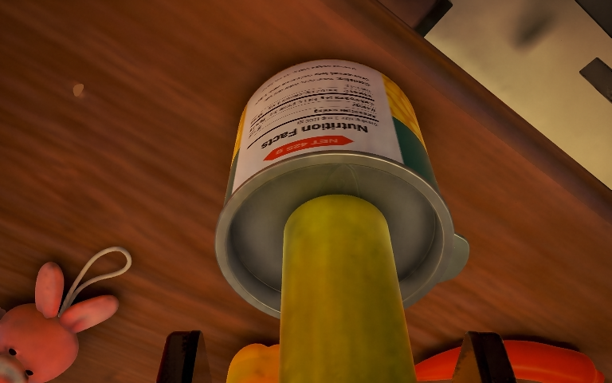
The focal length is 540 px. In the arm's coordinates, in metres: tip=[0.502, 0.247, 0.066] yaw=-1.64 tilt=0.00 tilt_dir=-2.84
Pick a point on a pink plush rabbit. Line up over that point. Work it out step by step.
Pink plush rabbit: at (35, 326)
Going straight down, the gripper lands at: (326, 232)
Offset right in the image: about -0.122 m
Offset up in the image: about -0.084 m
Image right, in the arm's axes = (cos(yaw), sin(yaw)) = (cos(-1.64), sin(-1.64)) = (-0.069, -0.998)
Image up, in the arm's axes = (-sin(yaw), cos(yaw)) = (0.998, -0.069)
Move = offset right * image right + offset up * image up = -0.122 * (-0.069, -0.998) + (-0.084) * (0.998, -0.069) = (-0.075, 0.128) m
Target = tip + move = (0.502, 0.247) + (-0.075, 0.128) = (0.427, 0.375) m
Length of the move = sqrt((-0.075)^2 + 0.128^2) = 0.148 m
Already lined up (within 0.02 m)? 0.148 >= 0.02, so no
